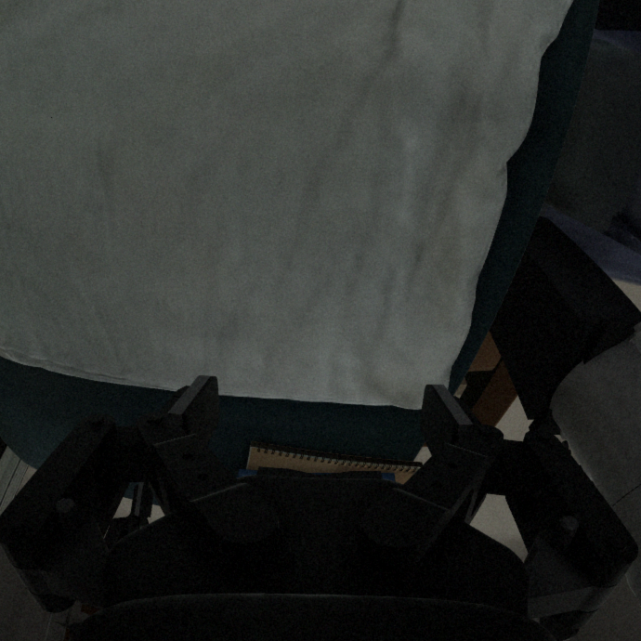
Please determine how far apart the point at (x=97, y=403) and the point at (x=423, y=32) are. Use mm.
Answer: about 479 millimeters
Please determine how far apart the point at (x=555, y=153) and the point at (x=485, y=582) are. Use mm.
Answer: about 254 millimeters
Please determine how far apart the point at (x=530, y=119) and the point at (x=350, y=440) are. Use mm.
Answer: about 354 millimeters
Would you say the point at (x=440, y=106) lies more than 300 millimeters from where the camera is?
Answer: no
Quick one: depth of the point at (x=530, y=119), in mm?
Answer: about 183 millimeters
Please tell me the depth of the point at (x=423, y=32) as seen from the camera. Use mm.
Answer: about 159 millimeters
